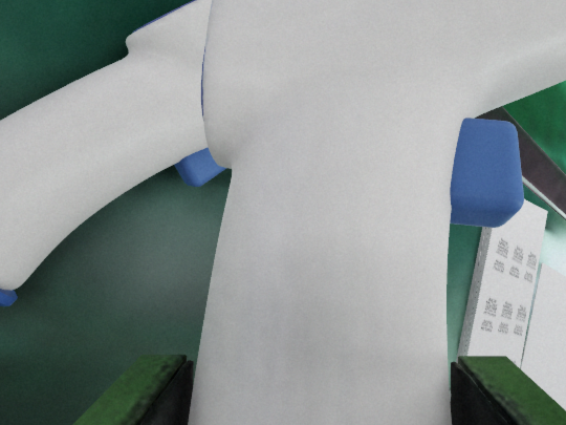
how far between the thermometer seen at (341, 354) and the spot at pixel (233, 6)
I need it in centimeters. 5.8 centimeters
the depth at the spot at pixel (171, 43)? I need it in centimeters. 14.5 centimeters
Depth ordering question: the spot at pixel (476, 56) in front of the thermometer seen at (341, 354) relative to the camera? Write 1 for yes and 0 for no. 0
What is the depth value of the spot at pixel (535, 137)? I need it in centimeters. 47.0 centimeters
In the actual world, the spot at pixel (171, 43) is how far from the spot at pixel (100, 146)? I need it in centimeters. 4.1 centimeters
Estimate the distance between the camera and the spot at pixel (233, 6). I need it in centimeters. 7.5 centimeters
Where along the depth axis is the spot at pixel (354, 373), counting from the camera? I need it in centimeters. 5.4 centimeters
